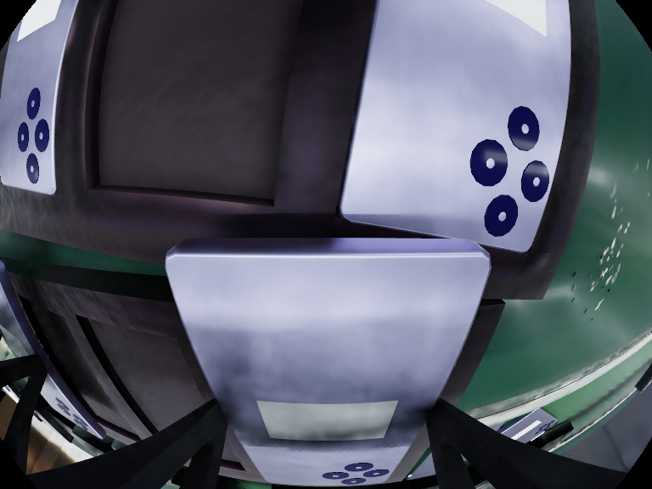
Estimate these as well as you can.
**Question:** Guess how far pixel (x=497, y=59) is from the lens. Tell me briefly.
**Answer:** Estimated at 51 mm.

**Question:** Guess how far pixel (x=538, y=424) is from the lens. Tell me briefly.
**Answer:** Estimated at 204 mm.

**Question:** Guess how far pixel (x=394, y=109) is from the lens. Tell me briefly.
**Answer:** Estimated at 60 mm.

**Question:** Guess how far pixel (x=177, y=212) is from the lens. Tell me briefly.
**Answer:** Estimated at 72 mm.

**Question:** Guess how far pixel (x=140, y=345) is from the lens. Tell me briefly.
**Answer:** Estimated at 108 mm.

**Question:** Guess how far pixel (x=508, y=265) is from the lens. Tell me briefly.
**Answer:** Estimated at 80 mm.

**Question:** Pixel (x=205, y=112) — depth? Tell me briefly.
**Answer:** I'd estimate 67 mm.

